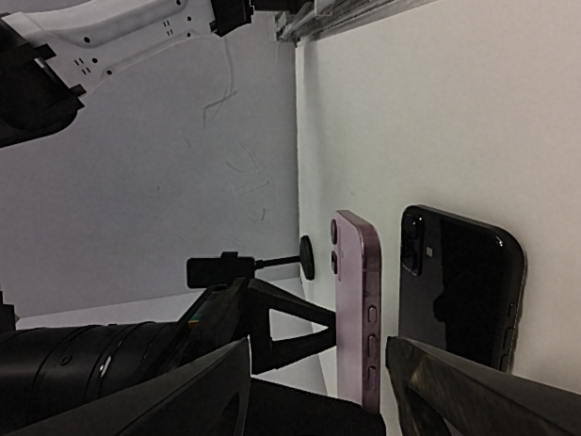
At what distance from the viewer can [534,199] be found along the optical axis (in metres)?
0.079

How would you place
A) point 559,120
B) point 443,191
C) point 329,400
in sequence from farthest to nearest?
point 443,191 > point 329,400 > point 559,120

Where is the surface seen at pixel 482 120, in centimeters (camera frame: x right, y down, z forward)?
(8.3, -4.2, 9.5)

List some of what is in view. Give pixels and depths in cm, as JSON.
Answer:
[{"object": "purple phone", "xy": [364, 374], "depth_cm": 9.5}]

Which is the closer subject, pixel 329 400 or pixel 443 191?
pixel 329 400

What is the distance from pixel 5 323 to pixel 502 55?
324mm

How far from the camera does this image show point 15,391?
0.119 metres

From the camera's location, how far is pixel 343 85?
0.247 metres

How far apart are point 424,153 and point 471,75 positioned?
1.72 inches

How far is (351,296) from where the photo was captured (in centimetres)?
11.0

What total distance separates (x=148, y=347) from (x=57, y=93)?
0.953 ft

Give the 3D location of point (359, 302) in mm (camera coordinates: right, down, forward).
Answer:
(29, 34, 95)

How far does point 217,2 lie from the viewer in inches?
11.81

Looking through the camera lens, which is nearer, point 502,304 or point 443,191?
point 502,304

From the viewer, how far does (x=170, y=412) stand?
3.4 cm

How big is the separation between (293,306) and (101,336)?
11.0 cm

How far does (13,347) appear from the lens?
0.439ft

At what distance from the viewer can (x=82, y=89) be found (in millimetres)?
264
